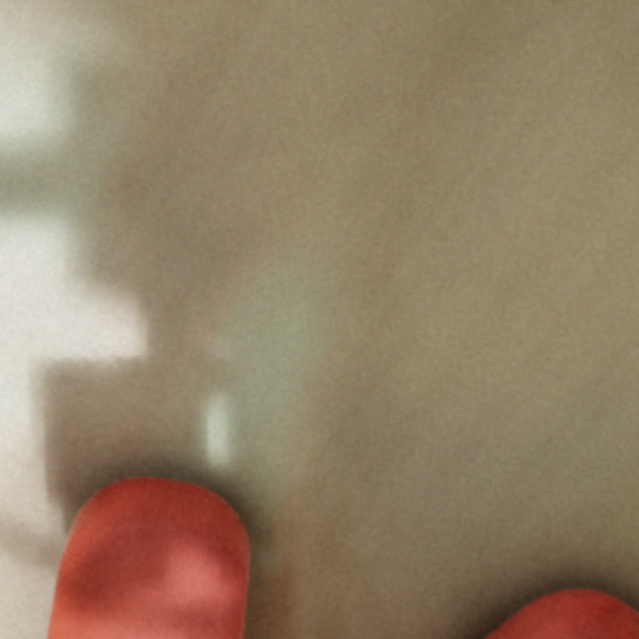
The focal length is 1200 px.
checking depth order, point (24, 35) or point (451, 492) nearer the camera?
Point (24, 35)
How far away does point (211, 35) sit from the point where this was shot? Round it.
21 cm
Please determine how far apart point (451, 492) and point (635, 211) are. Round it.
7 cm
